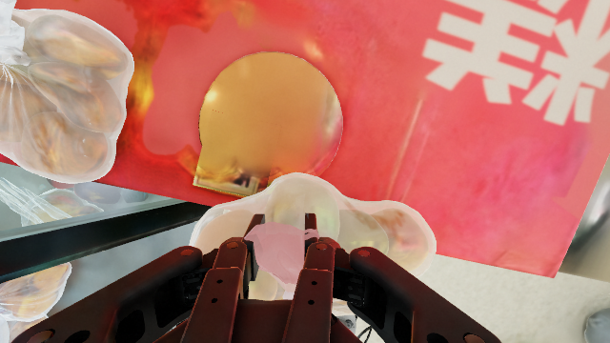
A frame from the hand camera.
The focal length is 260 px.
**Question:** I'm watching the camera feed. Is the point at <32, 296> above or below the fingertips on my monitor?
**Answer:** below

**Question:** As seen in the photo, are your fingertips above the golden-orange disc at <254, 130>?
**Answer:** no

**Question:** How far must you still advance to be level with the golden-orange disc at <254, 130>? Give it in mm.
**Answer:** 145 millimetres

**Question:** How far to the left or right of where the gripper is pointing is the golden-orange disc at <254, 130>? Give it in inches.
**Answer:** left: 1.8 inches

